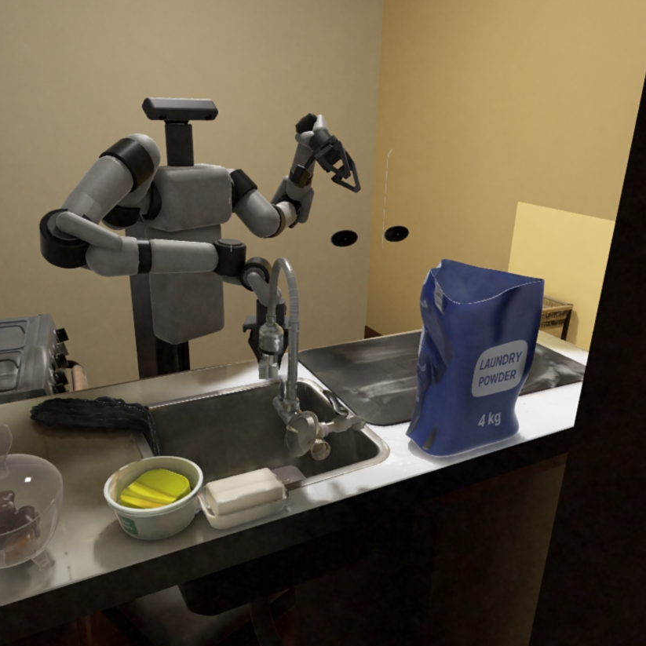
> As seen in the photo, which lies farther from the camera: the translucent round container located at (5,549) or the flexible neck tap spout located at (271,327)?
flexible neck tap spout
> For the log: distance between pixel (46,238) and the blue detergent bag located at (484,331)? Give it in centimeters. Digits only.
73.1
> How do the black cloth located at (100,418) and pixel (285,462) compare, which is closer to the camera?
black cloth located at (100,418)
